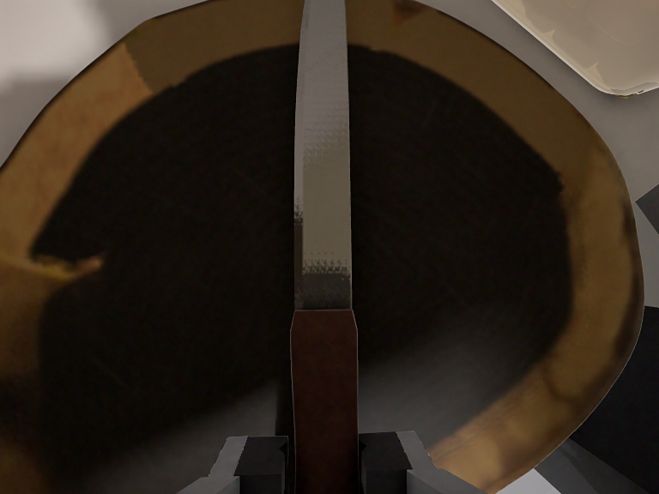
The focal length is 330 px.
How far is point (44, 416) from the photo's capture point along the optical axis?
10.9cm

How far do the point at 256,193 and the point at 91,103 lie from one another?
0.06 m

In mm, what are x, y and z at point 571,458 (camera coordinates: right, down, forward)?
(176, 154, 238)

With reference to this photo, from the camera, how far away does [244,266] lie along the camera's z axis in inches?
4.54

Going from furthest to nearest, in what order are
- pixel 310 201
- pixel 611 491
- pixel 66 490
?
pixel 611 491, pixel 66 490, pixel 310 201

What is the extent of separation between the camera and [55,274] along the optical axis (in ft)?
0.36

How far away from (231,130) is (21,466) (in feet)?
0.43

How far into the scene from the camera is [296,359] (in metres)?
0.07

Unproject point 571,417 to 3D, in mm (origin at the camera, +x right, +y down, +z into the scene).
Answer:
(91, 64, 123)

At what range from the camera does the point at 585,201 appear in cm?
12.6

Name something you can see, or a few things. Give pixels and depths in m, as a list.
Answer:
- knife (318, 78): 0.081 m

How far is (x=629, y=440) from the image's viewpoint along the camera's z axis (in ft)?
0.64

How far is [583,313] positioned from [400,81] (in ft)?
0.37

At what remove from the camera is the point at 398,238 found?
0.12 m

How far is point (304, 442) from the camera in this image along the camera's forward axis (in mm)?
74

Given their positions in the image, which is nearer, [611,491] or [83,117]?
[83,117]

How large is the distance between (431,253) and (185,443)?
109mm
